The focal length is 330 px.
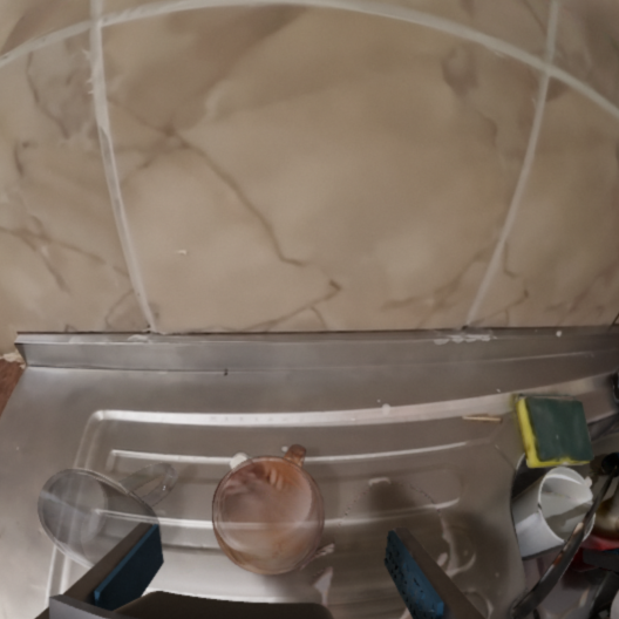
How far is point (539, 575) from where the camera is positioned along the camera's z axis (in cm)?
24.1

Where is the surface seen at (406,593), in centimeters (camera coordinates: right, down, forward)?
(3.6, 9.8, 8.0)

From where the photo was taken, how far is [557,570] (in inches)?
6.59

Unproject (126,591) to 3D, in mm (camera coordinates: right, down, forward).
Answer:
(-58, 92, 66)

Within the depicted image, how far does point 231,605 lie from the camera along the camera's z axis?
2.5 centimetres

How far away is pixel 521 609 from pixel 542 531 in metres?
0.090

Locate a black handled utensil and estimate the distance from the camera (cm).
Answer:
(553, 570), 16.9 cm

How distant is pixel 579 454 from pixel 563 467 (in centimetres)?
2.6

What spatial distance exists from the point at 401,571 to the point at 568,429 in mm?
337

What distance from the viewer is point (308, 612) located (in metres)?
0.024

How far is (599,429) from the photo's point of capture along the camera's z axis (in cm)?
34.0

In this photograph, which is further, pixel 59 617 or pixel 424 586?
pixel 424 586

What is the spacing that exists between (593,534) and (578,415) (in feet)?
0.496

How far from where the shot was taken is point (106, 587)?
5.7 cm

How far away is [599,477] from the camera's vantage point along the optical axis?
0.267 meters

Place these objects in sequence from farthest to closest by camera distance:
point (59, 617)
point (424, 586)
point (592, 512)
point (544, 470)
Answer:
point (544, 470) → point (592, 512) → point (424, 586) → point (59, 617)

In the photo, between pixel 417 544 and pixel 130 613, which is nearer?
pixel 130 613

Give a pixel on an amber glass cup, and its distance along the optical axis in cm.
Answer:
(254, 504), 16.8 cm

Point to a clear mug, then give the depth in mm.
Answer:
[96, 518], 137 mm

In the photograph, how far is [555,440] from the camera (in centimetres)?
27.4
